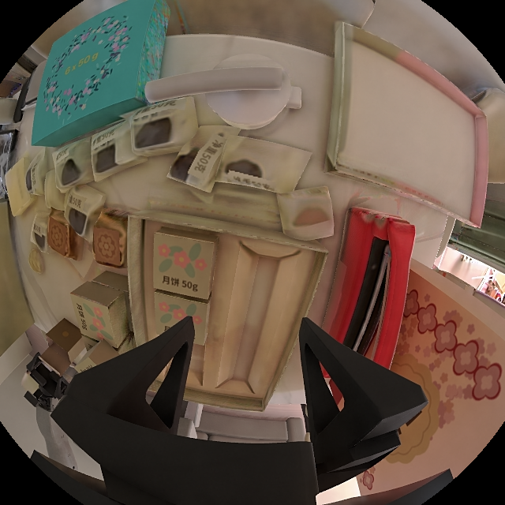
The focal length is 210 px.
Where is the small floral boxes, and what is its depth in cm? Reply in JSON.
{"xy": [176, 248], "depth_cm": 27.2}
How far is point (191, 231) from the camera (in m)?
0.301
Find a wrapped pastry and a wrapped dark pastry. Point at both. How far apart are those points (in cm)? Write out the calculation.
Wrapped pastry: pixel (307, 211), depth ≈ 27.5 cm
Wrapped dark pastry: pixel (289, 164), depth ≈ 27.9 cm
Gap across the image ≈ 7.3 cm
Depth gap = 27.9 − 27.5 = 0.4 cm
Total distance = √(gap across the image² + depth gap²) = √(7.3² + 0.4²) = 7.3 cm
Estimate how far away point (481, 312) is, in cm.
12.1
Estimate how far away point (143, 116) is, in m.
0.225
